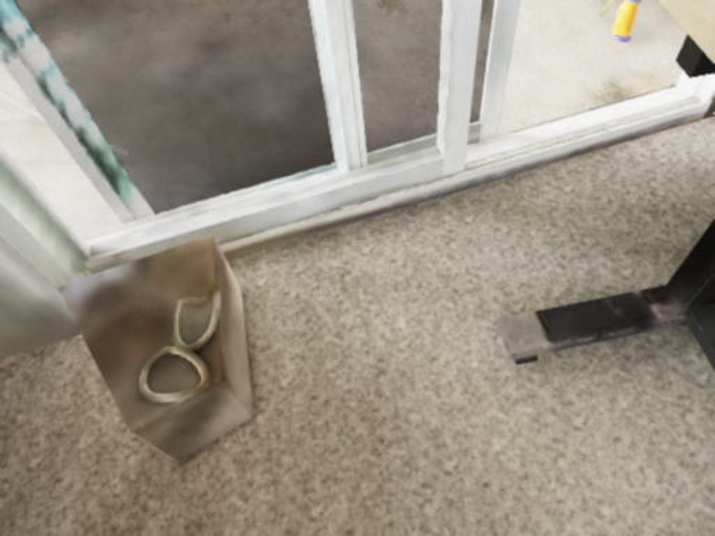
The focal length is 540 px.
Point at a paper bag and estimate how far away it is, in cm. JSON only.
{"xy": [194, 367], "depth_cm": 88.0}
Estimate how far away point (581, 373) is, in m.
1.021
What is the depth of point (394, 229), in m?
1.244
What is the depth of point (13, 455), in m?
1.036
